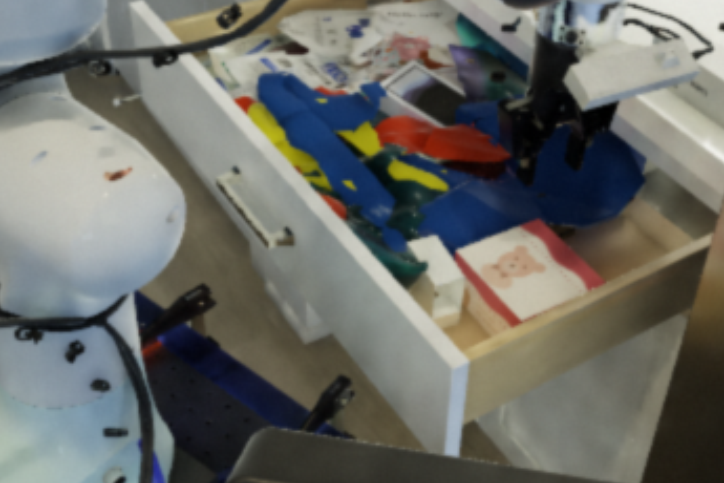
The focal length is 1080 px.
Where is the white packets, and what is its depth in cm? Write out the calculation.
Location: (343, 28)
Edges: (290, 35), (383, 35)
Span in the image = 383 - 290 = 93 px
Actual span ≈ 13.5 cm
Depth = focal length · actual span / span in the image = 1080 · 13.5 / 93 = 156.8 cm
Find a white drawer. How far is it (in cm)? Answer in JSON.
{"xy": [332, 267], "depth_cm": 117.8}
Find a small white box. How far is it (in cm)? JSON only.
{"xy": [452, 295], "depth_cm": 120.8}
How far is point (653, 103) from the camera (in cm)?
123.5
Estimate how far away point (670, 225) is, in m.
1.320
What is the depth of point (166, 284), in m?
2.250
